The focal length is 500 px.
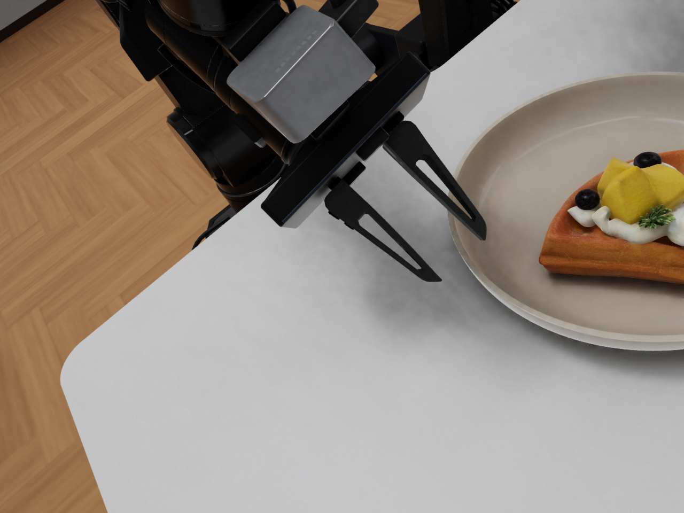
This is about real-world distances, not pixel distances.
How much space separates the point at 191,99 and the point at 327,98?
29.3cm

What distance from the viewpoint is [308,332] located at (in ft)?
1.154

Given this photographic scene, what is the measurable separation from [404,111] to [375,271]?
0.126 metres

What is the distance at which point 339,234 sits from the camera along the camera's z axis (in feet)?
1.308

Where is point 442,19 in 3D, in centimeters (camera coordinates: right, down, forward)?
(12.0, -28.3, 60.1)

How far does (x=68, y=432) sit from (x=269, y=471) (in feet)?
3.980

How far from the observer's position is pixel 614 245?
0.877ft

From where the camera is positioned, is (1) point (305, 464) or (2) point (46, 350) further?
(2) point (46, 350)

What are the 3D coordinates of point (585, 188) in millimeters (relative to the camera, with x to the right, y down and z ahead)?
(142, -39, 292)

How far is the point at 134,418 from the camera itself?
1.172ft

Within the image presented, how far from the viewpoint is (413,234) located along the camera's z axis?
37.3 cm

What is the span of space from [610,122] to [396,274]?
190 millimetres

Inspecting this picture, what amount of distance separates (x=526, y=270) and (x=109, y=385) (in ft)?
1.032

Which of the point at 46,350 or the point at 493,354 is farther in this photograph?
the point at 46,350

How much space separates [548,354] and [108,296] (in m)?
1.512

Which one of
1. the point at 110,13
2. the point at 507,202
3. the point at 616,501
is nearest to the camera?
the point at 616,501

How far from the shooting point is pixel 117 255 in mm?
1659

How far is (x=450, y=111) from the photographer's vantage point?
44.3 cm

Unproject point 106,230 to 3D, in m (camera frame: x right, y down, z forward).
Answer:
(-0.829, -0.091, 1.768)

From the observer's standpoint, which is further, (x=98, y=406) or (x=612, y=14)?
(x=612, y=14)

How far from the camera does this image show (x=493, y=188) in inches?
14.34

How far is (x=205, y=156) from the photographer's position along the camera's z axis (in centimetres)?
44.5

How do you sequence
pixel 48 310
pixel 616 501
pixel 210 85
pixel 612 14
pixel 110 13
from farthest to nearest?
pixel 48 310 > pixel 612 14 > pixel 110 13 > pixel 210 85 > pixel 616 501
